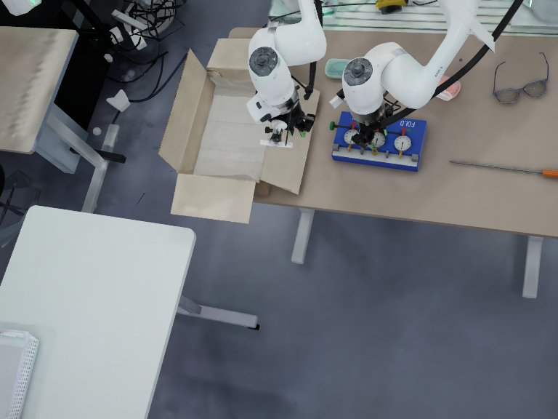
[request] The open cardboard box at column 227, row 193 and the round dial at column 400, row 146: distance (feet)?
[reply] 1.6
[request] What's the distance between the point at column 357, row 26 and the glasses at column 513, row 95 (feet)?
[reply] 2.1
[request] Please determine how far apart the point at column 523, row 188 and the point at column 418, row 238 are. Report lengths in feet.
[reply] 3.2
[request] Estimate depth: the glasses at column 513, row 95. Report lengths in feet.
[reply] 5.8
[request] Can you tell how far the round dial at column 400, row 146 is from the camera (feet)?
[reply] 5.8
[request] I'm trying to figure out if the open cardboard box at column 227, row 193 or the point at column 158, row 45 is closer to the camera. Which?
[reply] open cardboard box at column 227, row 193
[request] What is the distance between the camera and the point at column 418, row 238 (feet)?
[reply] 8.6
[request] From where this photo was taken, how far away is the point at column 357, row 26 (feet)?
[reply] 7.2
